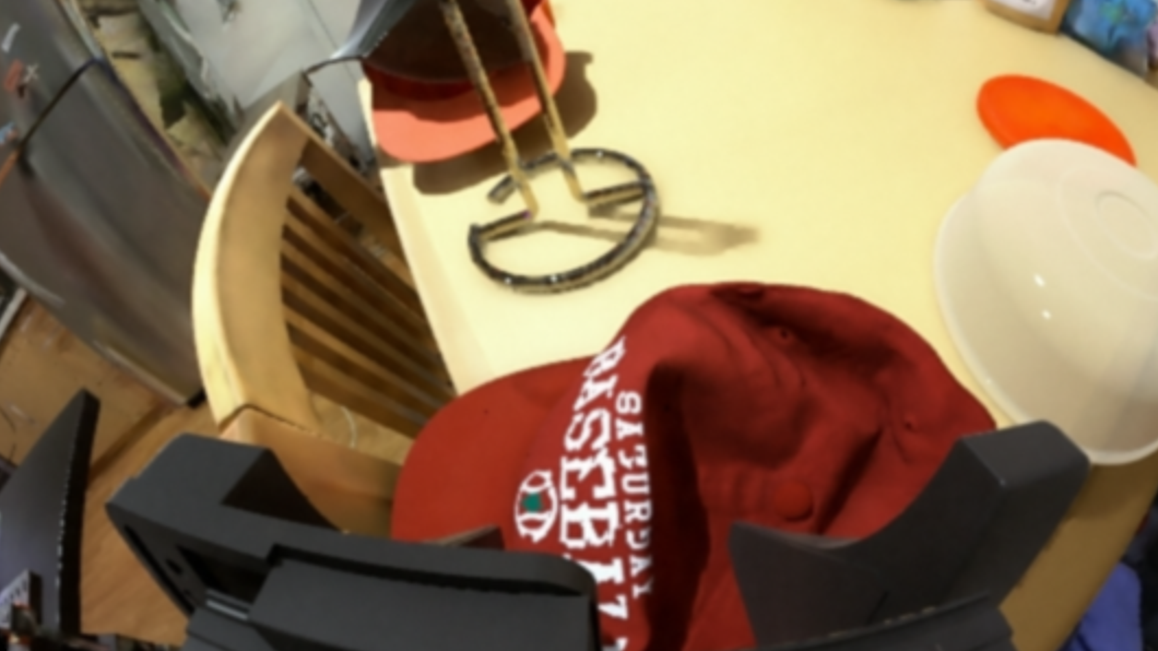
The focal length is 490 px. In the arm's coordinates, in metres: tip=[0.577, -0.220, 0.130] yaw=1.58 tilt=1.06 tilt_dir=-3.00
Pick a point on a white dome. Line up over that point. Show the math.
White dome: at (1080, 304)
Where the gripper would land: (647, 556)
Gap right in the image ≈ 0.204 m
Gap up in the image ≈ 0.054 m
Image right, in the arm's axes = (cos(yaw), sin(yaw)) = (cos(1.58), sin(1.58)) = (-0.009, 1.000)
Image up, in the arm's axes = (-sin(yaw), cos(yaw)) = (-1.000, -0.009)
Move = gap right × image right + gap up × image up = 0.204 × (-0.009, 1.000) + 0.054 × (-1.000, -0.009) = (-0.056, 0.204) m
Target = tip + move = (0.577, -0.220) + (-0.056, 0.204) = (0.521, -0.016) m
Distance to move = √((-0.056)² + 0.204²) = 0.212 m
Lined up to begin with (within 0.02 m)? 0.212 ≥ 0.02, so no
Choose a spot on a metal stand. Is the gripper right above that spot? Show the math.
Metal stand: at (505, 280)
Where the gripper would land: (647, 556)
Gap right in the image ≈ -0.079 m
Gap up in the image ≈ 0.161 m
Image right, in the arm's axes = (cos(yaw), sin(yaw)) = (cos(1.58), sin(1.58)) = (-0.009, 1.000)
Image up, in the arm's axes = (-sin(yaw), cos(yaw)) = (-1.000, -0.009)
Move = gap right × image right + gap up × image up = -0.079 × (-0.009, 1.000) + 0.161 × (-1.000, -0.009) = (-0.160, -0.080) m
Target = tip + move = (0.577, -0.220) + (-0.160, -0.080) = (0.417, -0.300) m
Distance to move = √((-0.160)² + (-0.080)²) = 0.179 m
Lined up (within 0.02 m)? 0.179 ≥ 0.02, so no
